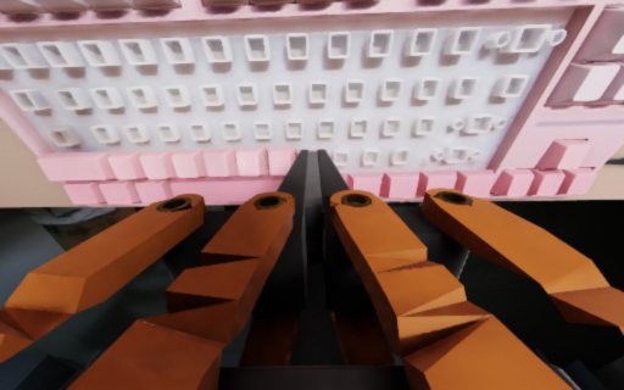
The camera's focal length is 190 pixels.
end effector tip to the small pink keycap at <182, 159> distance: 8cm
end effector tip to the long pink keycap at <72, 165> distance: 14cm
